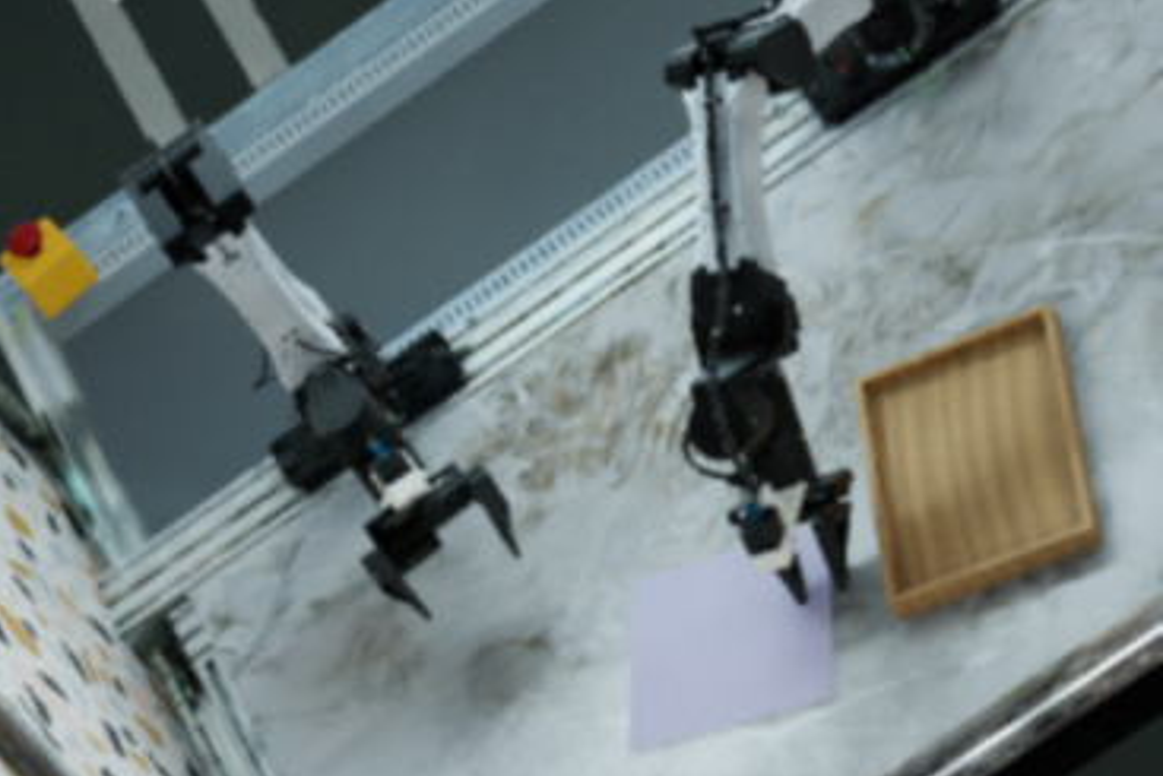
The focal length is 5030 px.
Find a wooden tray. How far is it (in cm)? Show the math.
Position in the image: (1015, 562)
Endpoints: (900, 607), (1099, 531)
Apparent span = √((1099 − 900)² + (607 − 531)²) = 213 px
Real span ≈ 18.2 cm
Distance from the camera = focal length × real span / apparent span = 5030 × 18.2 / 213 = 429.8 cm
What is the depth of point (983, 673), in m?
4.295
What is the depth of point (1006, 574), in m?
4.330
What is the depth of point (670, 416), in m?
4.652
